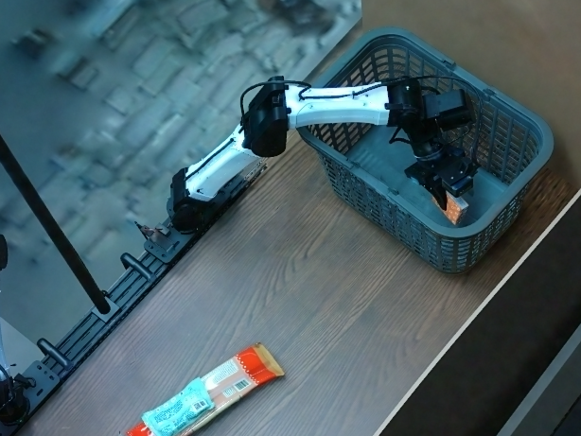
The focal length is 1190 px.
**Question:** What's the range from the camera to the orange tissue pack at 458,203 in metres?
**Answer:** 2.20 m

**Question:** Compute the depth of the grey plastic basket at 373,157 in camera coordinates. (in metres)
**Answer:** 2.44 m

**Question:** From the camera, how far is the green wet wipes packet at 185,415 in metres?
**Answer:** 2.18 m

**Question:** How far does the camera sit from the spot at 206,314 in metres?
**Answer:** 2.34 m

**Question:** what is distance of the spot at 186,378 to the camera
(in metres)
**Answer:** 2.28 m

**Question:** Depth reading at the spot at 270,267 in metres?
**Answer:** 2.37 m

